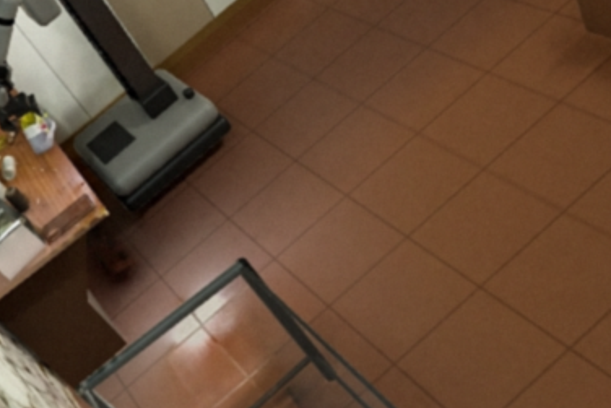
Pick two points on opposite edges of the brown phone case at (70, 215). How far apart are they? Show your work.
Actual span ≈ 16.3 cm
Edges: (45, 236), (91, 199)
Span in pixels = √((91 − 45)² + (236 − 199)²) = 59 px
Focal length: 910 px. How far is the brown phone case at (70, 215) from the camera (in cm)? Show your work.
Depth = focal length × actual span ÷ span in pixels = 910 × 16.3 ÷ 59 = 251.4 cm
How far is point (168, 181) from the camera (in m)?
3.283
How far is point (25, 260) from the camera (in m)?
2.517
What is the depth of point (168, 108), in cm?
335.3
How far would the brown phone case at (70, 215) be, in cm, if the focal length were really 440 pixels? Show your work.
Depth = focal length × actual span ÷ span in pixels = 440 × 16.3 ÷ 59 = 121.6 cm
